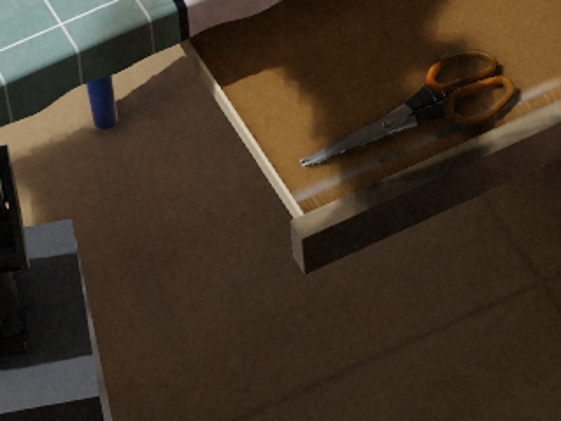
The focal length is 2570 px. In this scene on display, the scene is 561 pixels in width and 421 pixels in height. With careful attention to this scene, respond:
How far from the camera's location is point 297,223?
1.767 m

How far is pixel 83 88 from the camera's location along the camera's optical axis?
106.83 inches

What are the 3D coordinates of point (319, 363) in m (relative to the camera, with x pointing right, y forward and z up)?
(0.038, 2.491, -0.148)

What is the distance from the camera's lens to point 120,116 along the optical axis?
2.688 metres

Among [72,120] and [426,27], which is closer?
[426,27]

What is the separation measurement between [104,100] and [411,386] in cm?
44.9

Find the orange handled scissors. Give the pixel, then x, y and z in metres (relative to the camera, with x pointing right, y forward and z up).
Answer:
(472, 83), at (0.138, 1.845, 0.091)

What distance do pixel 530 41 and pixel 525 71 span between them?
1.12 inches

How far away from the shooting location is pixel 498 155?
1801mm

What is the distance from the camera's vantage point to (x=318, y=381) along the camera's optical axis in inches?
97.59

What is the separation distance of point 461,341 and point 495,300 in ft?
0.189

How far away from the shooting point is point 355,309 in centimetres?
252.6

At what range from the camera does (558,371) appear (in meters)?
2.471

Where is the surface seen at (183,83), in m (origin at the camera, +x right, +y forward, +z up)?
(-0.102, 2.710, 0.134)

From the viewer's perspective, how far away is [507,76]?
6.077 feet

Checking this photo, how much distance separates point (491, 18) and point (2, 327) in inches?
18.89
